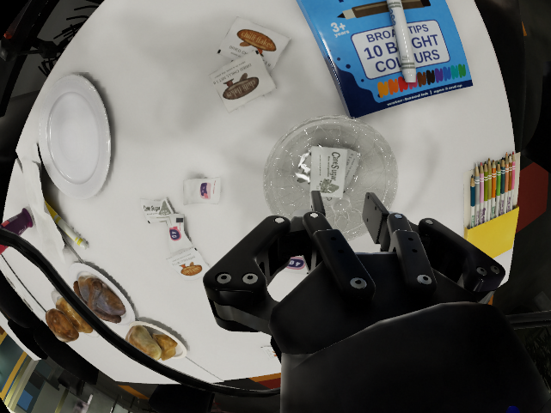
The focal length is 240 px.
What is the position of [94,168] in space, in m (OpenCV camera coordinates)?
(-0.264, -0.058, 0.274)

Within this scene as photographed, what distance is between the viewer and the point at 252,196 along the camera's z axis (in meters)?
0.279

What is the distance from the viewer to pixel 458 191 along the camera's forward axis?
0.824 feet

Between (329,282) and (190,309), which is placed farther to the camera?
(190,309)

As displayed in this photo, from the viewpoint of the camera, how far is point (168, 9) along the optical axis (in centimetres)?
18.6

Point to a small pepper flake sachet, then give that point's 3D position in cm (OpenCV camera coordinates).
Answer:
(192, 261), at (-12.1, 7.9, 32.7)

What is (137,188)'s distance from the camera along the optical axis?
28.5 cm

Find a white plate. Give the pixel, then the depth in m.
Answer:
(74, 273), 0.372 m

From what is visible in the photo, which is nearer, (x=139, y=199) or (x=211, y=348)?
(x=139, y=199)

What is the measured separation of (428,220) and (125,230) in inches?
14.97

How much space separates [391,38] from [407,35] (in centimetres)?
1.7

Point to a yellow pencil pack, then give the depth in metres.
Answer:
[500, 236], 0.261 metres

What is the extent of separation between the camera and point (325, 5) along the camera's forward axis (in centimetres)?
16.8

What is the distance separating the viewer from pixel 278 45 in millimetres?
201

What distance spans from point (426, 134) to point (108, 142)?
38.7 cm

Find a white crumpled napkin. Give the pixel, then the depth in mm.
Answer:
[39,205], 296 mm

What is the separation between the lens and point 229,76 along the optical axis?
218 mm

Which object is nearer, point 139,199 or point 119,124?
point 119,124

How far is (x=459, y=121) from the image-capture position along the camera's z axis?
213 mm

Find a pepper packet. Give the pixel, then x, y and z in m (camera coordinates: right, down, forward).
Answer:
(241, 42), at (-0.037, -0.167, 0.202)

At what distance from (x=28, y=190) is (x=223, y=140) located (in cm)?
43.8

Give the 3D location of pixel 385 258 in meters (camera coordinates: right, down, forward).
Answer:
(0.047, 0.022, 0.092)
